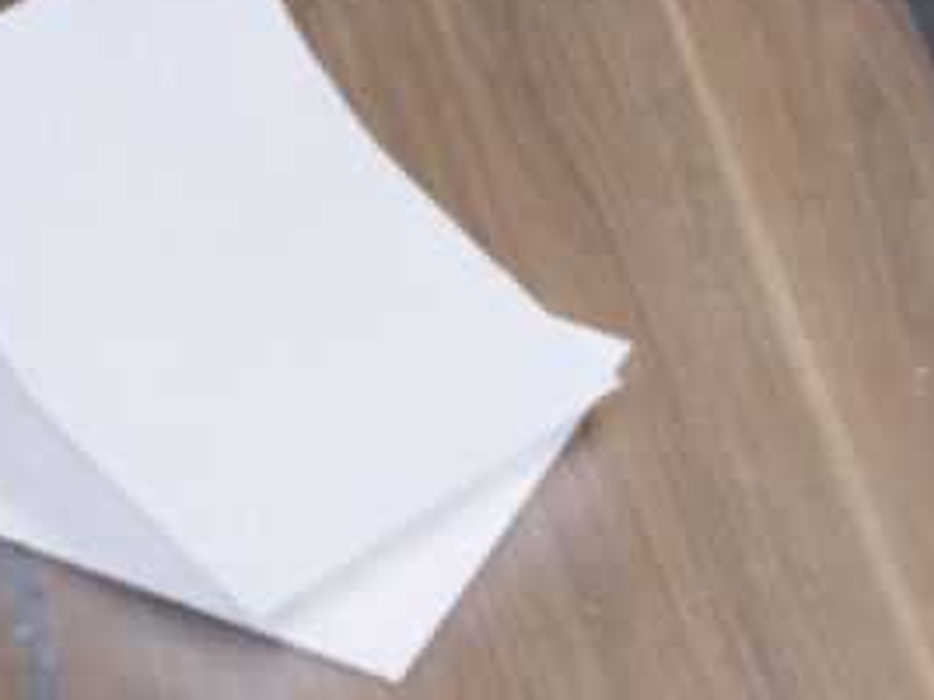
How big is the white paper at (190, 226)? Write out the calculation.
True span ≈ 26.9 cm
Edge pixels: (7, 8), (426, 508)
Span in the image = √((426 − 7)² + (508 − 8)²) = 652 px
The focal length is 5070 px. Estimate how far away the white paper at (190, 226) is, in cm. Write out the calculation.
Depth = focal length × true span / span in the image = 5070 × 26.9 / 652 = 209.2 cm
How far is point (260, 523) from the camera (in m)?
2.044
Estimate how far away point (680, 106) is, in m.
2.315
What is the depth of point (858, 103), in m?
2.325
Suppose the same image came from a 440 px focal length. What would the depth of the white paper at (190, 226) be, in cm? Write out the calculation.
Depth = focal length × true span / span in the image = 440 × 26.9 / 652 = 18.2 cm
